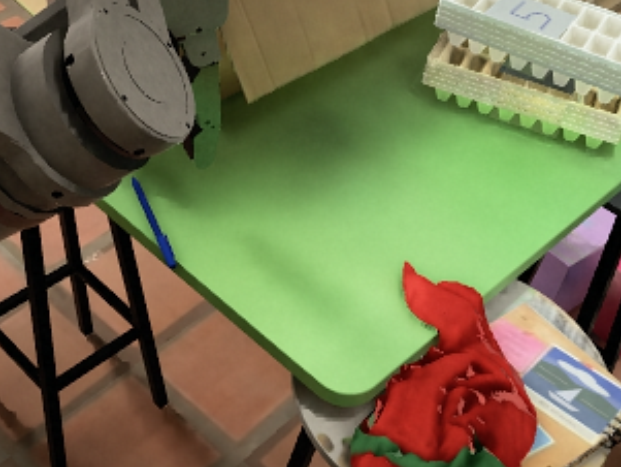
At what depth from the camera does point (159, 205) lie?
100.4 cm

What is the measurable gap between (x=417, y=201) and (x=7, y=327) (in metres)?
0.99

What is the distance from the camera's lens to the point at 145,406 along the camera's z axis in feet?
5.36

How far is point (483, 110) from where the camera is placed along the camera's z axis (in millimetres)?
1167

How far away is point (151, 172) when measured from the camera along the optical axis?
1040 millimetres

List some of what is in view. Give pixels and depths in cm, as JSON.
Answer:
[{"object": "spiral notebook", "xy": [572, 424], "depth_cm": 88.7}, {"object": "white ice tray", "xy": [617, 46], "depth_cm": 108.8}, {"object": "round stool", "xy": [322, 418], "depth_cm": 88.2}]

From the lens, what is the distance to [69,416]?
5.252 ft

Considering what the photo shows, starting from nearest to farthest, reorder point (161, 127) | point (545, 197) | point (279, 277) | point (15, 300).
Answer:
point (161, 127) → point (279, 277) → point (545, 197) → point (15, 300)

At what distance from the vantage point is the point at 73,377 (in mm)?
1403

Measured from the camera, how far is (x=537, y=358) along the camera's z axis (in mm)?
940

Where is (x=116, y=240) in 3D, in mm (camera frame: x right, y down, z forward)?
(-282, 10, 1338)

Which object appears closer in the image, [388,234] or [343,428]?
[343,428]

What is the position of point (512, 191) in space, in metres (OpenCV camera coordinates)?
(0.229, -0.048, 1.077)

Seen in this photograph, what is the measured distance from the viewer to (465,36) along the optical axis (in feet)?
3.70

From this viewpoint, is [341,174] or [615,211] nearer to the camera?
[341,174]

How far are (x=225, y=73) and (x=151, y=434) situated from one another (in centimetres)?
73.9

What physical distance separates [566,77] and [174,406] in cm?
90.2

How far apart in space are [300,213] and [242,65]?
18.0cm
